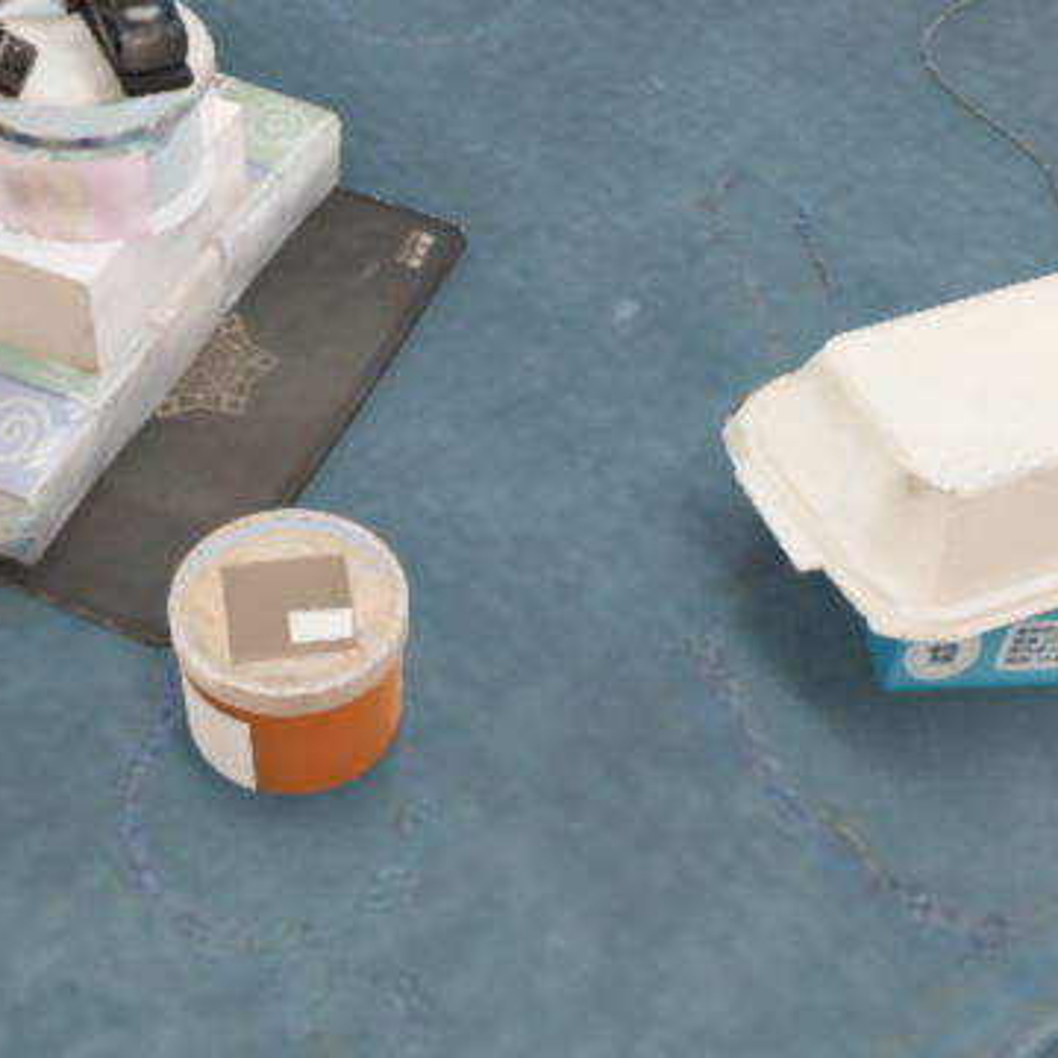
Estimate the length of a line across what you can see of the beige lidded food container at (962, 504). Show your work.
Physical size ≈ 12.0 cm
Edge pixels: (953, 302), (1055, 608)
Size in the image = √((1055 - 953)² + (608 - 302)²) = 323 px
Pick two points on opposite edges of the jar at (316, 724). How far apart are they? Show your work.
Physical size ≈ 7.5 cm
Edge pixels: (191, 731), (396, 720)
Size in the image = √((396 - 191)² + (731 - 720)²) = 205 px
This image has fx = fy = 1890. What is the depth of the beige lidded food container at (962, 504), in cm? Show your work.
Distance = focal length · physical size / size in the image = 1890 · 12.0 / 323 = 70.2 cm
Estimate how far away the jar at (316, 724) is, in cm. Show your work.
Distance = focal length · physical size / size in the image = 1890 · 7.5 / 205 = 69.1 cm
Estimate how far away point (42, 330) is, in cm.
76.7
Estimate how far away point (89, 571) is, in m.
0.760
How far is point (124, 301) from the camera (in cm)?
77.0
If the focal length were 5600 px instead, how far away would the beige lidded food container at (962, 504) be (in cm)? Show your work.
Distance = focal length · physical size / size in the image = 5600 · 12.0 / 323 = 208.0 cm
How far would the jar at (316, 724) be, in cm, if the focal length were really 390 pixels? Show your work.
Distance = focal length · physical size / size in the image = 390 · 7.5 / 205 = 14.3 cm
